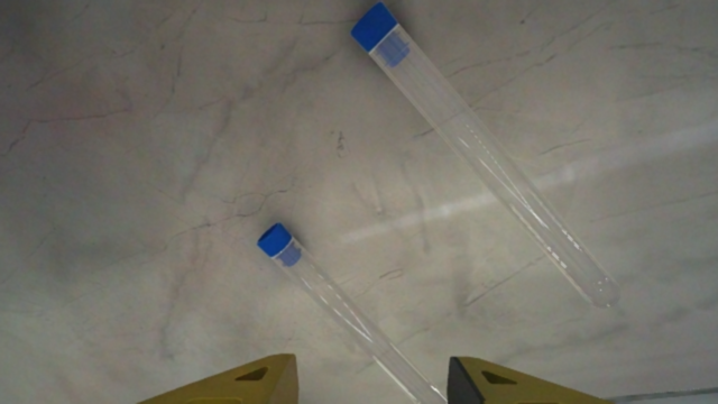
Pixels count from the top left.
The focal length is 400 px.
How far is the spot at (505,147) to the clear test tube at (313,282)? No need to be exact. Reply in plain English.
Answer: distance from the spot at (505,147) to the clear test tube at (313,282) is roughly 0.11 meters
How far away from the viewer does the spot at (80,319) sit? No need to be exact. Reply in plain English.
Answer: Seen from the camera, the spot at (80,319) lies at a depth of 0.27 meters.
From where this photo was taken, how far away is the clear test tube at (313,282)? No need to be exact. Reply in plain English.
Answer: By my estimate, the clear test tube at (313,282) is 0.20 meters from the camera.
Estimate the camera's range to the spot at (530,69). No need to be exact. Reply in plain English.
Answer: Looking through the camera, the spot at (530,69) is about 0.15 meters away.
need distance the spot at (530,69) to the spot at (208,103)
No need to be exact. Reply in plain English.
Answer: The spot at (208,103) lies at a distance from the spot at (530,69) of about 0.14 meters.
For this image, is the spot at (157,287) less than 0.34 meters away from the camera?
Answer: Yes.
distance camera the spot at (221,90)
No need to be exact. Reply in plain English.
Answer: The spot at (221,90) is at a depth of 0.18 meters.
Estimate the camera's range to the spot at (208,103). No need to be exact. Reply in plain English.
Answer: The spot at (208,103) lies at roughly 0.18 meters from the camera.
